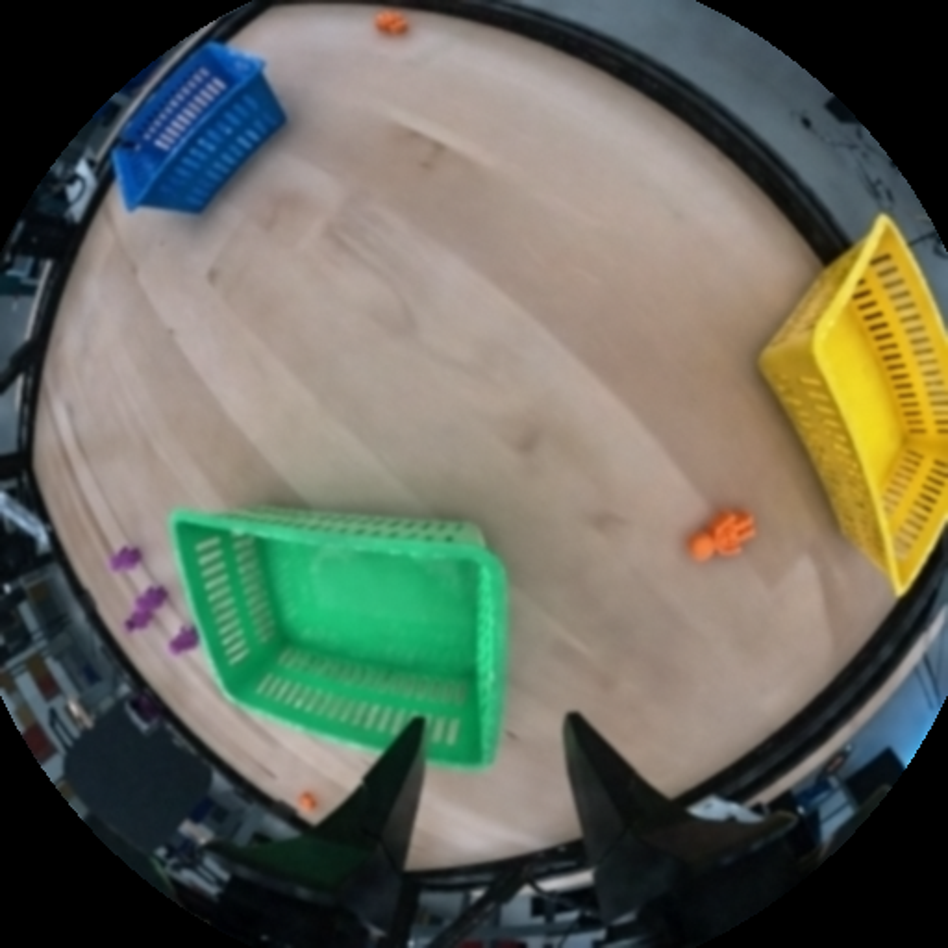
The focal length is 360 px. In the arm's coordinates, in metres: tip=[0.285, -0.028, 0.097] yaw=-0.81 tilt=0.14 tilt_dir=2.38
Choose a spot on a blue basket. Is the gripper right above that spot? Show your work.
Blue basket: pixel (187, 193)
Going straight down, the gripper lands at: (497, 694)
Gap right in the image ≈ -0.193 m
Gap up in the image ≈ 0.248 m
Image right, in the arm's axes = (cos(yaw), sin(yaw)) = (cos(-0.81), sin(-0.81)) = (0.689, -0.724)
Image up, in the arm's axes = (-sin(yaw), cos(yaw)) = (0.724, 0.689)
Move = gap right × image right + gap up × image up = -0.193 × (0.689, -0.724) + 0.248 × (0.724, 0.689) = (0.047, 0.311) m
Goal = tip + move = (0.285, -0.028) + (0.047, 0.311) = (0.332, 0.283) m
Distance to move = √(0.047² + 0.311²) = 0.315 m
Lined up (within 0.02 m)? 0.315 ≥ 0.02, so no
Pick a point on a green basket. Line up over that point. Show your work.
Green basket: pixel (415, 593)
Going straight down, the gripper lands at: (497, 694)
Gap right in the image ≈ -0.046 m
Gap up in the image ≈ 0.008 m
Image right, in the arm's axes = (cos(yaw), sin(yaw)) = (cos(-0.81), sin(-0.81)) = (0.689, -0.724)
Image up, in the arm's axes = (-sin(yaw), cos(yaw)) = (0.724, 0.689)
Move = gap right × image right + gap up × image up = -0.046 × (0.689, -0.724) + 0.008 × (0.724, 0.689) = (-0.026, 0.039) m
Goal = tip + move = (0.285, -0.028) + (-0.026, 0.039) = (0.259, 0.011) m
Distance to move = √((-0.026)² + 0.039²) = 0.047 m
Lined up before the move (within 0.02 m)? 0.047 ≥ 0.02, so no
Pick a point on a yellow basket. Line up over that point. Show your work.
Yellow basket: pixel (808, 367)
Going straight down, the gripper lands at: (497, 694)
Gap right in the image ≈ 0.112 m
Gap up in the image ≈ 0.120 m
Image right, in the arm's axes = (cos(yaw), sin(yaw)) = (cos(-0.81), sin(-0.81)) = (0.689, -0.724)
Image up, in the arm's axes = (-sin(yaw), cos(yaw)) = (0.724, 0.689)
Move = gap right × image right + gap up × image up = 0.112 × (0.689, -0.724) + 0.120 × (0.724, 0.689) = (0.164, 0.002) m
Goal = tip + move = (0.285, -0.028) + (0.164, 0.002) = (0.449, -0.026) m
Distance to move = √(0.164² + 0.002²) = 0.164 m
Lined up before the move (within 0.02 m)? 0.164 ≥ 0.02, so no
